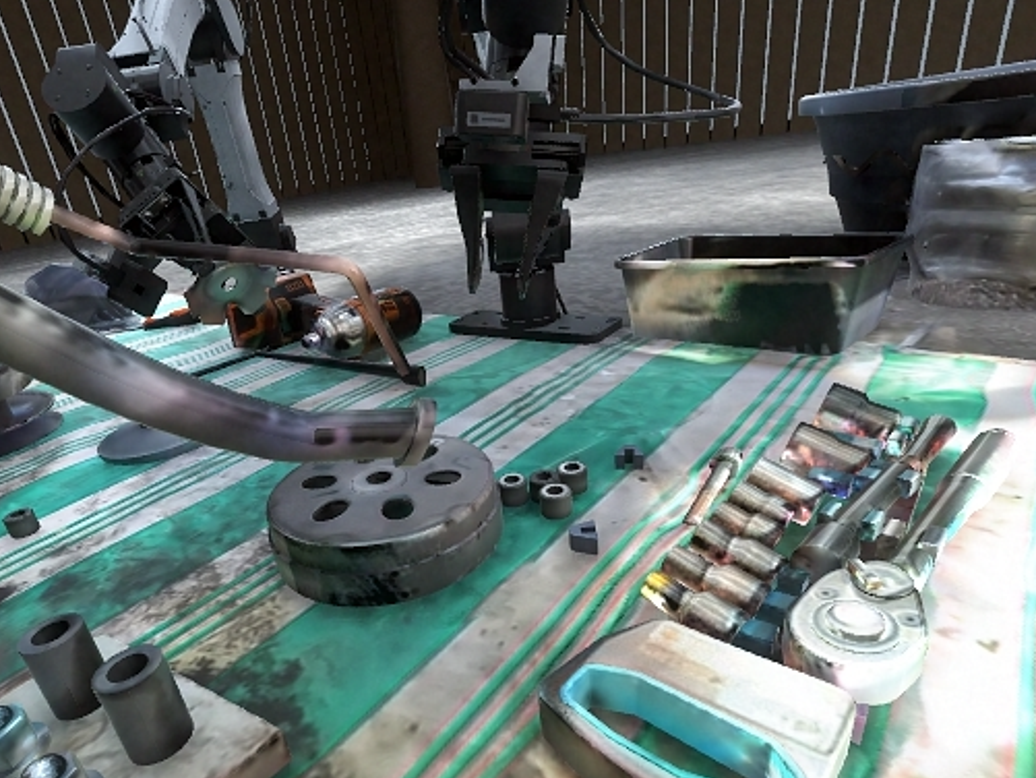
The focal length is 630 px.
the black plastic tub @ column 834, row 282 or the grey clutch bell nearer camera	The grey clutch bell
the dark grey hollow cylinder @ column 145, row 683 length estimate	0.044 metres
